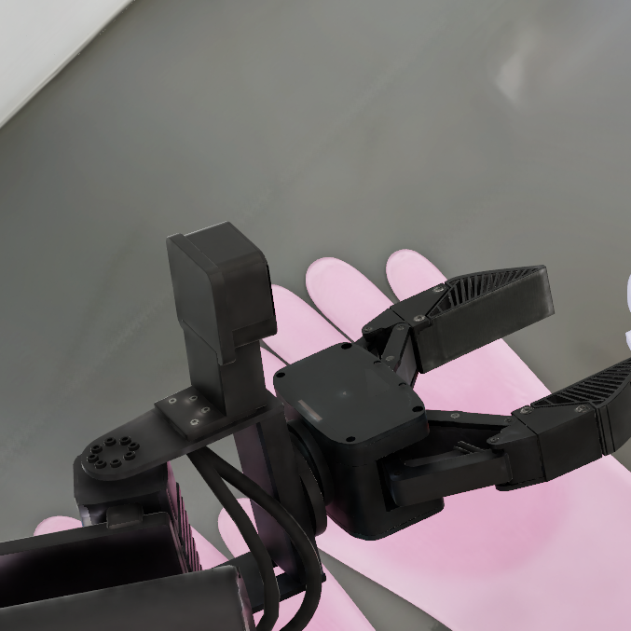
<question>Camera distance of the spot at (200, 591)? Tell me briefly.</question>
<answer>Maybe 177 centimetres.</answer>
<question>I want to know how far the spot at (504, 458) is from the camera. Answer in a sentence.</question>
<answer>It's roughly 185 centimetres from the lens.</answer>
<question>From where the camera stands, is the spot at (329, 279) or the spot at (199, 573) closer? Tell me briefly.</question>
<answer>Closer: the spot at (199, 573)</answer>
